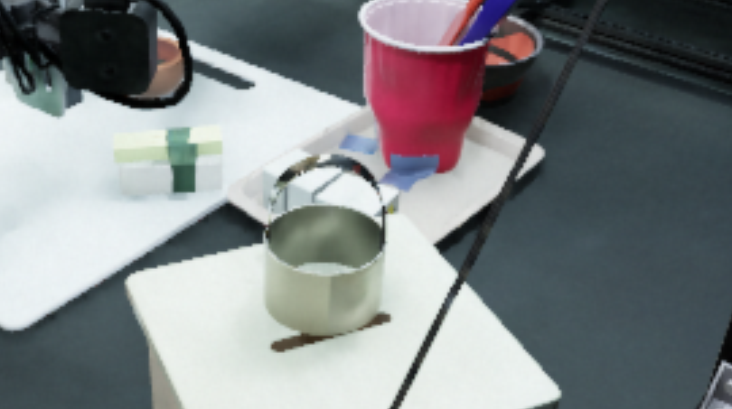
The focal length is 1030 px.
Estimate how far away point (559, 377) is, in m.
0.61
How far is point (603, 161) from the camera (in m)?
0.82
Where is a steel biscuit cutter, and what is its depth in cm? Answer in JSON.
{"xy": [307, 299], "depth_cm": 44.7}
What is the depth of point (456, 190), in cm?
76.4
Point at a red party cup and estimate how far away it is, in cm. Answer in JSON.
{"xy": [399, 71], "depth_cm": 71.7}
